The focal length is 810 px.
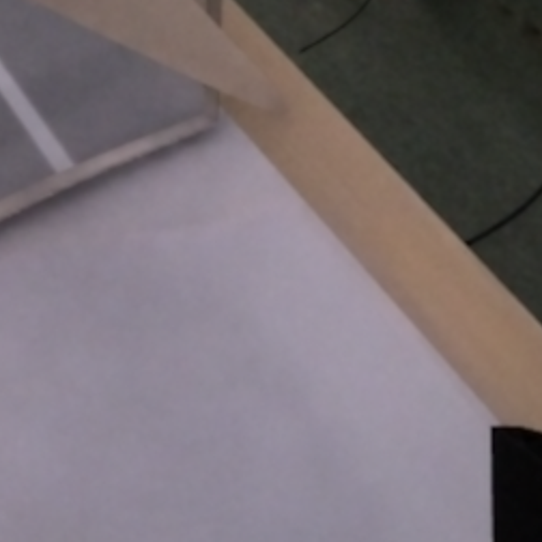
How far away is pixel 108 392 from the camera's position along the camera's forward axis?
1.122ft

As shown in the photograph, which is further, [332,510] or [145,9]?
[332,510]

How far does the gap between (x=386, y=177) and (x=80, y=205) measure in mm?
186

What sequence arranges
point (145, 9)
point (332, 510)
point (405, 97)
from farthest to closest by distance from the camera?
point (405, 97)
point (332, 510)
point (145, 9)

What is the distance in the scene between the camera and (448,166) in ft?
4.521

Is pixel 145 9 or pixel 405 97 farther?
pixel 405 97

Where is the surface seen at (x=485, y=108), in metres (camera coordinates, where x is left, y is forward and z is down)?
(-0.382, 1.483, -0.293)

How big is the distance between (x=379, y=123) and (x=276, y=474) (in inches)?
43.32

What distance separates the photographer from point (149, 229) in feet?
1.273

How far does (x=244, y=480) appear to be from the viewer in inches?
13.49

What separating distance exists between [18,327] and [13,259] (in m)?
0.034

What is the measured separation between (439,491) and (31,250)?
0.675 ft

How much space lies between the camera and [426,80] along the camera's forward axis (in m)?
1.476

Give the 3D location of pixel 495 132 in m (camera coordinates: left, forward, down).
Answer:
(-0.392, 1.458, -0.246)

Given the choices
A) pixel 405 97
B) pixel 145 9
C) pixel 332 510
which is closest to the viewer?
pixel 145 9

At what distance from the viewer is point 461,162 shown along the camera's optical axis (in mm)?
1393

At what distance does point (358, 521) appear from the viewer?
350mm

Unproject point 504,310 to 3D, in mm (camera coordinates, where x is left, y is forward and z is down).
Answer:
(-123, 454, 20)

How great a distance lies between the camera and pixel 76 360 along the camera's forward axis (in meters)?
0.344

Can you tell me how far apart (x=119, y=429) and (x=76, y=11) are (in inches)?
6.57

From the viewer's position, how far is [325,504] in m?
0.349

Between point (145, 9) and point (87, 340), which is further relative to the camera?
point (87, 340)

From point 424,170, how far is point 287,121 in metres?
0.915
